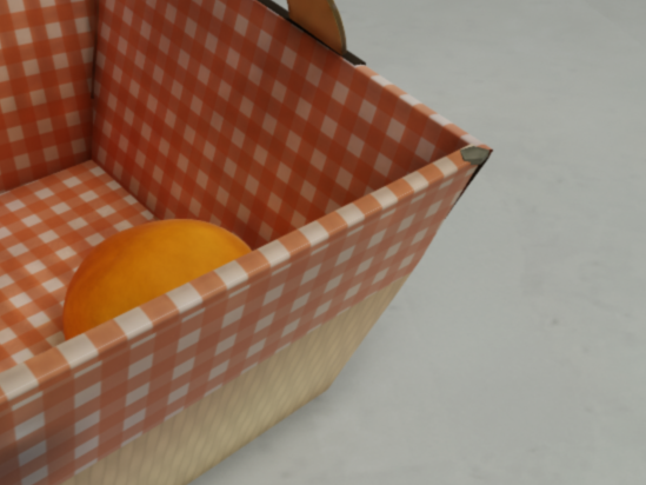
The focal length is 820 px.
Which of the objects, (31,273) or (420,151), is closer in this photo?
(420,151)

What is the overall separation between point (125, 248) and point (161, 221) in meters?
0.014

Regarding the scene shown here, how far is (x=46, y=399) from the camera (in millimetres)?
138

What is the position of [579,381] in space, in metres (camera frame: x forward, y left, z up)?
(0.277, -0.089, -0.049)

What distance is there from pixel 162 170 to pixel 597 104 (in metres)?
0.248

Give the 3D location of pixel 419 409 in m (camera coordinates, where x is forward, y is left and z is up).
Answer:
(0.260, -0.031, -0.054)

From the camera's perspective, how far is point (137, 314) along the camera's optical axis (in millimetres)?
145

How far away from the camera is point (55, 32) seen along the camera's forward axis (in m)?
0.291

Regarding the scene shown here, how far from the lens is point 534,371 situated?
10.96 inches

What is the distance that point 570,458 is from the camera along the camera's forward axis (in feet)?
0.827

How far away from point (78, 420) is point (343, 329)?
0.087m

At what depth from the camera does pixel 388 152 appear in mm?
218

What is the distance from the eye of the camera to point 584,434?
0.853 feet

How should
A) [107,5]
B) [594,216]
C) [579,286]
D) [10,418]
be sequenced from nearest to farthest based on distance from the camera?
1. [10,418]
2. [107,5]
3. [579,286]
4. [594,216]

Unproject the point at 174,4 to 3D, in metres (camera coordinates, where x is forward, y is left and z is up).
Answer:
(0.266, 0.046, 0.074)

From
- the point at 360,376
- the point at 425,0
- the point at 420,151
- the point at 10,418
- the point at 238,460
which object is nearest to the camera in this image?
the point at 10,418

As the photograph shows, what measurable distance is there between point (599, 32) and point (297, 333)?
374 mm

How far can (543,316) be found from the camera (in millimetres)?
300

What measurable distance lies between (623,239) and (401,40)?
0.567 ft

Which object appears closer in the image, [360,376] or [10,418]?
[10,418]

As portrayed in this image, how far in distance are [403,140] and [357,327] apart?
54 mm

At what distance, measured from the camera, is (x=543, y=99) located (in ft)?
1.384

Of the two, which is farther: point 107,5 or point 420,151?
point 107,5
